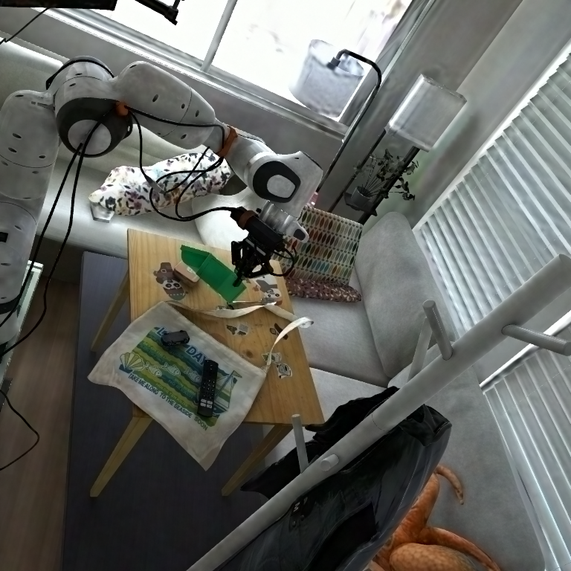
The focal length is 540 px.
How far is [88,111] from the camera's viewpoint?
87.3 centimetres

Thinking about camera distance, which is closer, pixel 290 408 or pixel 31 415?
pixel 290 408

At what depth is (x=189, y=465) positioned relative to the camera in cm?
171.2

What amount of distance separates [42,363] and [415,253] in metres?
1.750

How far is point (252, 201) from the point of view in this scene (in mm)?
2444

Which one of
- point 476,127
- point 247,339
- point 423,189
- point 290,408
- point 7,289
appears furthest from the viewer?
point 423,189

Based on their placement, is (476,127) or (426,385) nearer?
(426,385)

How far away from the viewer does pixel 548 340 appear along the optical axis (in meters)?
0.621

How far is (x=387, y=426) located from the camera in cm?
84.6

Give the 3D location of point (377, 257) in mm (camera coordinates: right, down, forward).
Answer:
(476, -145, 2785)

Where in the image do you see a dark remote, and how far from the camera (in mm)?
[204,390], 1250 mm

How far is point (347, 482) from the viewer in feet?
2.900

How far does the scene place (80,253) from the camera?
2340 millimetres

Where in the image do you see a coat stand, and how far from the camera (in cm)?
(513, 319), 68.3 cm

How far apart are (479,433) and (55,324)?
5.850 feet

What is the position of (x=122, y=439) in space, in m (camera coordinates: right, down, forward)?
(-0.404, 0.380, 1.329)

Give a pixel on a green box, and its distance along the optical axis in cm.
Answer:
(210, 273), 128.1 cm

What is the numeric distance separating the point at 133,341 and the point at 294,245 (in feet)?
4.393

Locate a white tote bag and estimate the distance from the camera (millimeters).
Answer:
(163, 398), 1200 millimeters

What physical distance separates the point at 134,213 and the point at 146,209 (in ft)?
0.170

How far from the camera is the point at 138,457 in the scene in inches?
64.88
